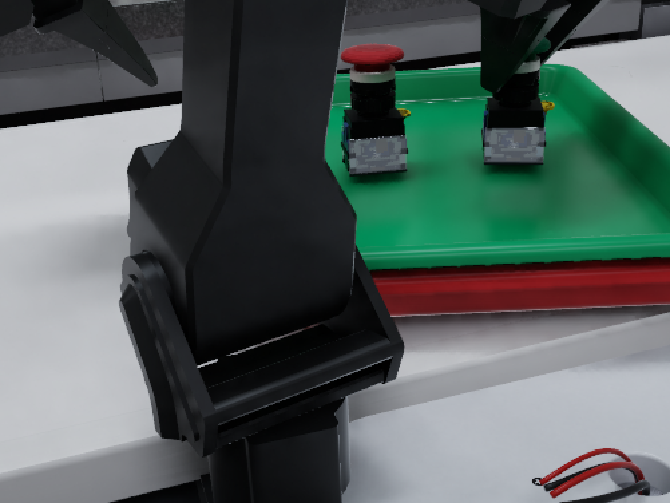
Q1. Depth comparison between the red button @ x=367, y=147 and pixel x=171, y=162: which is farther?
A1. The red button @ x=367, y=147 is deeper.

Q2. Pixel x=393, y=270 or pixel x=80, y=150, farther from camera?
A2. The farther one is pixel x=80, y=150.

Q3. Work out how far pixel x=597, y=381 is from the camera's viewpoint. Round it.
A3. Maybe 41cm.

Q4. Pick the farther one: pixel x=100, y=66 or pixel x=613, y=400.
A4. Pixel x=100, y=66 is deeper.

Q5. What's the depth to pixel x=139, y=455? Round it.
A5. Pixel x=139, y=455 sits about 37cm away.

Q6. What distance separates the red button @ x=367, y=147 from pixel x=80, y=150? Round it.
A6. ~28cm

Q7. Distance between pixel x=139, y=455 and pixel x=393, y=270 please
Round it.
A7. I get 14cm.

